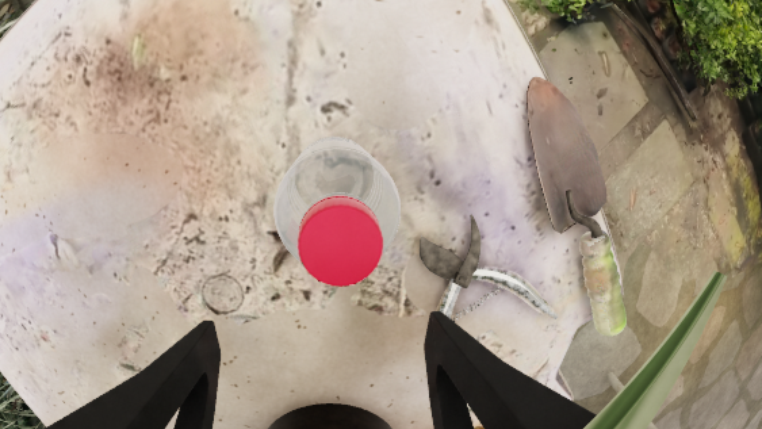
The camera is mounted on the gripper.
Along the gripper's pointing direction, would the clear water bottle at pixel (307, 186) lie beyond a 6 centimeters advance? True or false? True.
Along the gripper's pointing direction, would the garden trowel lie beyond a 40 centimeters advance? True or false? False.
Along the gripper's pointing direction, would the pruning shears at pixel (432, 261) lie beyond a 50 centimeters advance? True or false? False.
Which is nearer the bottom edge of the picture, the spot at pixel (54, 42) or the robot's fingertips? The robot's fingertips.
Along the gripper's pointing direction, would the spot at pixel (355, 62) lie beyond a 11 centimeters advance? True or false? True.
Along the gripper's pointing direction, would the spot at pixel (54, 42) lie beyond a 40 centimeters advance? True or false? False.
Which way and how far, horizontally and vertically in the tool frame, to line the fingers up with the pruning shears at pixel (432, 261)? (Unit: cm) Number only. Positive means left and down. (-9.2, 11.8)
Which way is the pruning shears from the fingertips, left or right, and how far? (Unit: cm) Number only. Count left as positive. -9.2
